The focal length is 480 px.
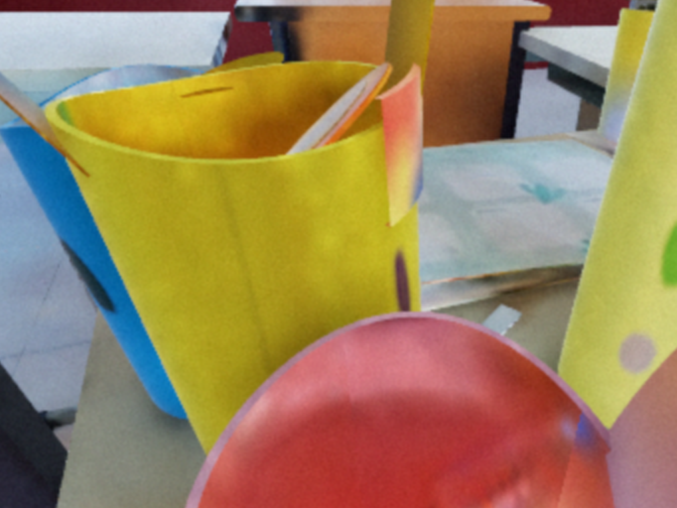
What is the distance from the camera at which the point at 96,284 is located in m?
0.164

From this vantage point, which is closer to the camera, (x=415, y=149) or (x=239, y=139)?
(x=415, y=149)

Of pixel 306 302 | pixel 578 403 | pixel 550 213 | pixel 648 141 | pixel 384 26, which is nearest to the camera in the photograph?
pixel 578 403

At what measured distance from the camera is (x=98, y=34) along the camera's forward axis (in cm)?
105.1

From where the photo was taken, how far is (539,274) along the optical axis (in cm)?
25.6

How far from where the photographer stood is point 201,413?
114 millimetres

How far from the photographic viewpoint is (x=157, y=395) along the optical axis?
191 millimetres

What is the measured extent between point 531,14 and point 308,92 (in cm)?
108.3

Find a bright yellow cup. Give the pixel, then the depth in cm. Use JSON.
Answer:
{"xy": [269, 209], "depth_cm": 8.2}

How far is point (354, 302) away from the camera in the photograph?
96 mm

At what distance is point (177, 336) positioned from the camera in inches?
3.94

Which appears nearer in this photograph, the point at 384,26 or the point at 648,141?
the point at 648,141

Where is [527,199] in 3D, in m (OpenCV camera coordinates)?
(0.132, -0.036, 0.326)

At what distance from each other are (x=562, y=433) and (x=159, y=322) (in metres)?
0.080

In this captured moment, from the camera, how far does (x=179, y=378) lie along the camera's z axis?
11.1 cm

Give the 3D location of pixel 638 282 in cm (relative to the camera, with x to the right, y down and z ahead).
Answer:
(9.3, 0.9, 13.6)

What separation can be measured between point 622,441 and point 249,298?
0.066 m

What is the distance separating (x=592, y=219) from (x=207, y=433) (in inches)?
10.71
